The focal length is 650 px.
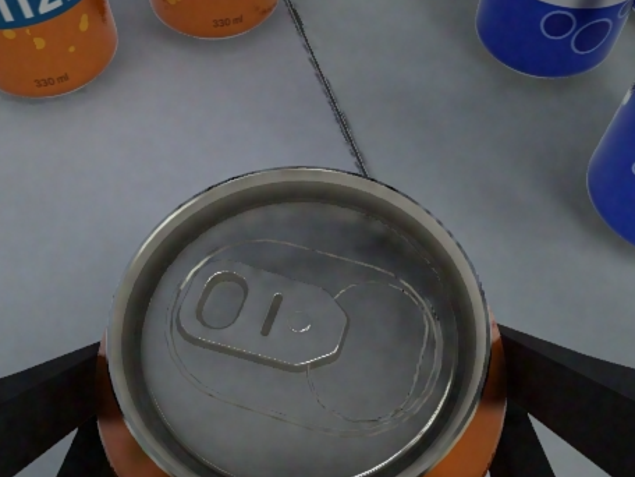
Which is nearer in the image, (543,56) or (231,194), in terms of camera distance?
(231,194)

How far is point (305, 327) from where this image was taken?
0.093 meters

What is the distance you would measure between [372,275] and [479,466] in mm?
31

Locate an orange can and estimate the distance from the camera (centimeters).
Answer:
(287, 421), 8.7 centimeters

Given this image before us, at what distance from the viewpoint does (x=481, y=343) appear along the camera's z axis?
3.51 inches

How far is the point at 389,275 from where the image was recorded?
10.0 centimetres

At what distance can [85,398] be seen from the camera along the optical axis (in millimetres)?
100

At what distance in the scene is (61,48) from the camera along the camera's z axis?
0.275 m

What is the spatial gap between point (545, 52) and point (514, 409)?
219 millimetres

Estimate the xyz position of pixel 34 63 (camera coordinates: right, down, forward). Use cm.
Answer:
(-12.0, -7.4, 27.5)

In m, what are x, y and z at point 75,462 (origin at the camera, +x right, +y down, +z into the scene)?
(-0.040, 0.037, 0.107)

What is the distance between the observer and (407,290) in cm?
9.8

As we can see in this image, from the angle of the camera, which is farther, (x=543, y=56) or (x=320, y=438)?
(x=543, y=56)

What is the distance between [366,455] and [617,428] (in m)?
0.031

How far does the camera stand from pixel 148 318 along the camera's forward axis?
0.096 meters

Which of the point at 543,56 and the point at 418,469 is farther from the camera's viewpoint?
the point at 543,56

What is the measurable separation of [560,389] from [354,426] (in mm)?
27

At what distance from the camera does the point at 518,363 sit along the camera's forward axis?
0.324 ft
